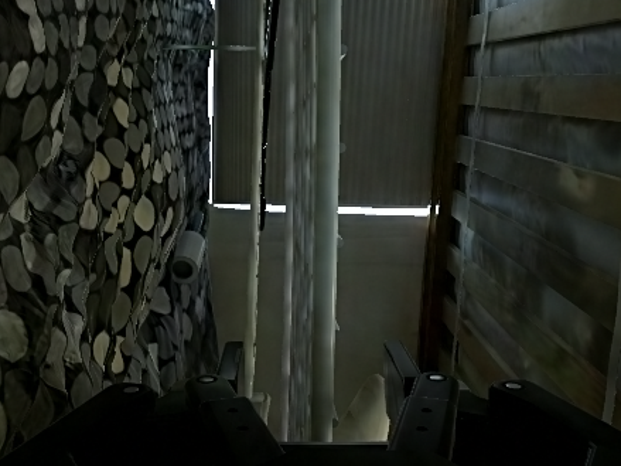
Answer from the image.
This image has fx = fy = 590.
The camera sees the white wire rack at 256,139 at a depth of 19.8 inches.
The camera sees the white cylinder at 186,257 at a depth of 43.6 inches.
The camera sees point 181,88 at a depth of 42.6 inches.
The camera sees point 108,378 at a depth of 23.3 inches.
The camera sees point 163,143 at a depth of 31.3 inches.
The camera sees point 333,255 at a depth of 6.6 inches.
